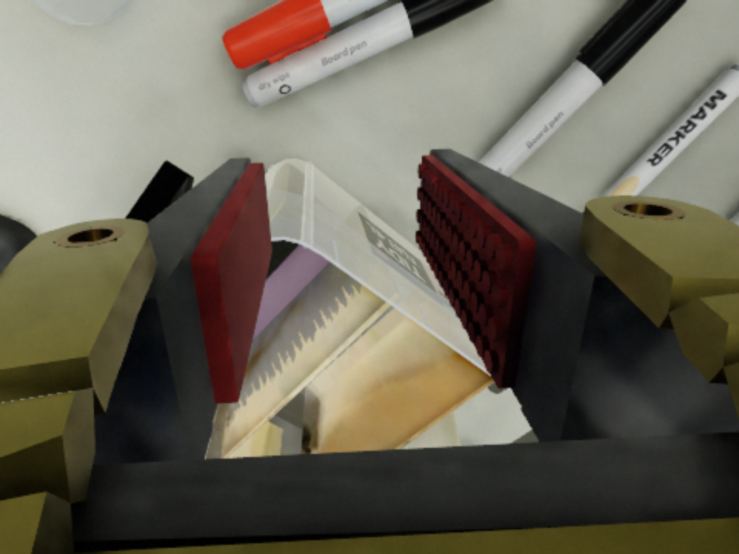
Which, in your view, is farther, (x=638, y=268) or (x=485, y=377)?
(x=485, y=377)

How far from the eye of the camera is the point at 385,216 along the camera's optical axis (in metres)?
0.297

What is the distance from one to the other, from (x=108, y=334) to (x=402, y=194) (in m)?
0.268

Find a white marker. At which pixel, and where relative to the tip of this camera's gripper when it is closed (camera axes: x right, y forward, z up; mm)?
(388, 31), offset (15, 114, 98)

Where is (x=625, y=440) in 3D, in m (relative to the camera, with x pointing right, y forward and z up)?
(0.014, 0.027, -0.009)

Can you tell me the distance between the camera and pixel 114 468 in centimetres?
2.4

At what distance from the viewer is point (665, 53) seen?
0.863ft

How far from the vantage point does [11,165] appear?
252mm

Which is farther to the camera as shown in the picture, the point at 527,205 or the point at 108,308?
the point at 527,205

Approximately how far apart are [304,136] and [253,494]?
0.258 meters

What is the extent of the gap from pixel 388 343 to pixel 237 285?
25.5 centimetres

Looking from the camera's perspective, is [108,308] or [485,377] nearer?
[108,308]

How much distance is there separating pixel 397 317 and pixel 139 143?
19.0cm

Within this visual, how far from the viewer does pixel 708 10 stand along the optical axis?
25.4 centimetres

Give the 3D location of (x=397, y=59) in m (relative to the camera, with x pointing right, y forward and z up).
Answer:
(0.014, 0.248, 0.112)

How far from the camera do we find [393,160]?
0.278 m

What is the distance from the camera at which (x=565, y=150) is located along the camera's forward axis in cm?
28.6

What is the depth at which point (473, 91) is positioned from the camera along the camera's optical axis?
0.262 meters
